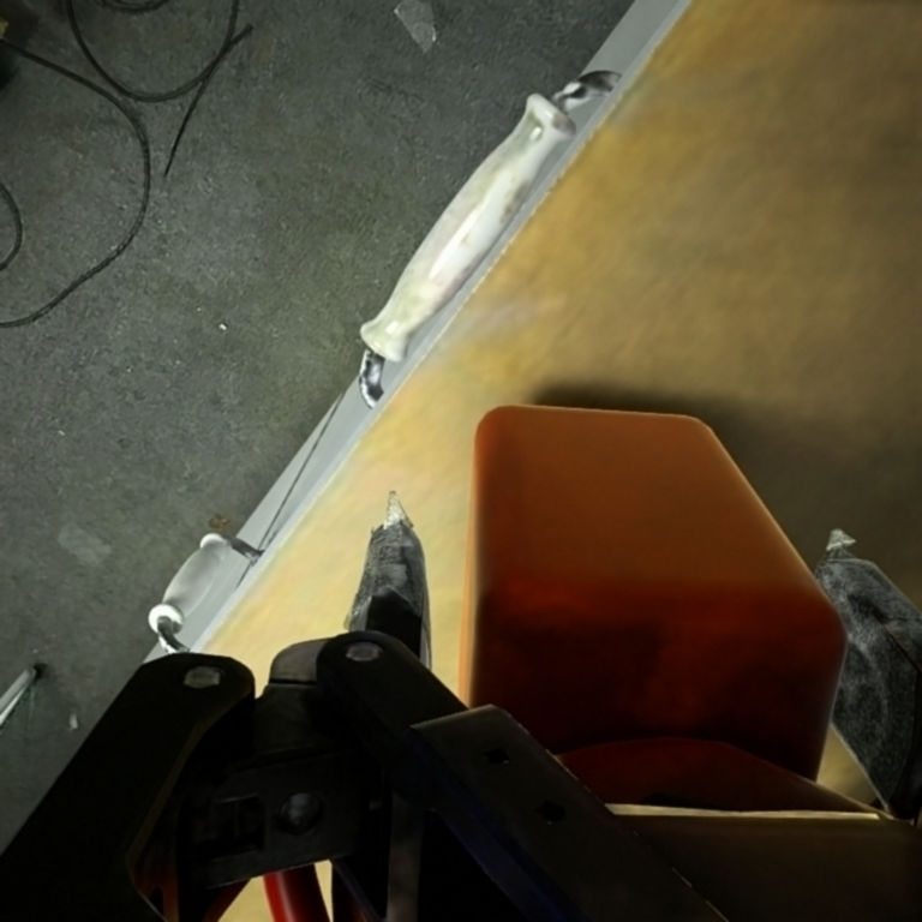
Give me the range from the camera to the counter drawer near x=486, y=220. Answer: I'd estimate 314 mm.
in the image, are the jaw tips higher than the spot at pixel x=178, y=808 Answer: Yes.
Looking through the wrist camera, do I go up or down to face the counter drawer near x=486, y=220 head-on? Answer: Go up.
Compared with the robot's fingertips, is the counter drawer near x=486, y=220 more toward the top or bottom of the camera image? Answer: The counter drawer near x=486, y=220 is nearer the top of the camera image than the robot's fingertips.
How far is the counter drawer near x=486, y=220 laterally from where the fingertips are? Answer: Probably 13 mm to the left.
